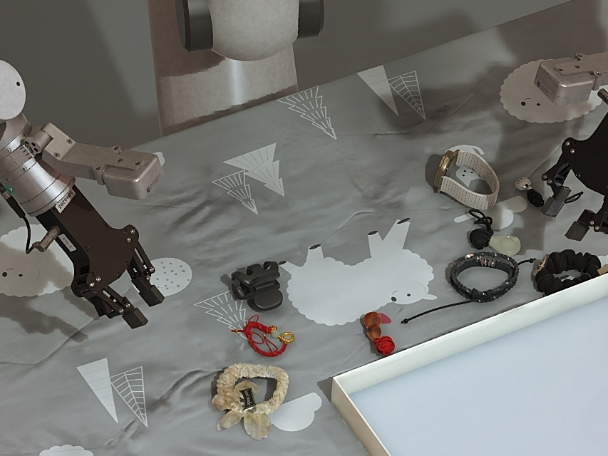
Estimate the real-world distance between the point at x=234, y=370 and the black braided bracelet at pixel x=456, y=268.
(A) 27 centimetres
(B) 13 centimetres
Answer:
A
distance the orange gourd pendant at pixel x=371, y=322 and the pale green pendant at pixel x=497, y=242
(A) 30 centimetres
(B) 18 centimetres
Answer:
B
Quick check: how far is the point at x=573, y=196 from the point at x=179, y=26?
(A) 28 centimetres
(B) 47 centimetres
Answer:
B
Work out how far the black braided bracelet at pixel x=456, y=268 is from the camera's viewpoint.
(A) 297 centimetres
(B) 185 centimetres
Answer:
A
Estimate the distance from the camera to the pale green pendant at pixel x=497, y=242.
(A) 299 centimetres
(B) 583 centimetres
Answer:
A
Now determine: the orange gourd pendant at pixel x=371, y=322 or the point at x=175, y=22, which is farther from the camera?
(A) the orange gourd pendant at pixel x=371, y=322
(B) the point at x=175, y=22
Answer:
B
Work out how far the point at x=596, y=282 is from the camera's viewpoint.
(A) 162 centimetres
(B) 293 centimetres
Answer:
B
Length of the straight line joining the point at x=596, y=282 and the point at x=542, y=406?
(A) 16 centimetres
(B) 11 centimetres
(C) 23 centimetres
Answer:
A
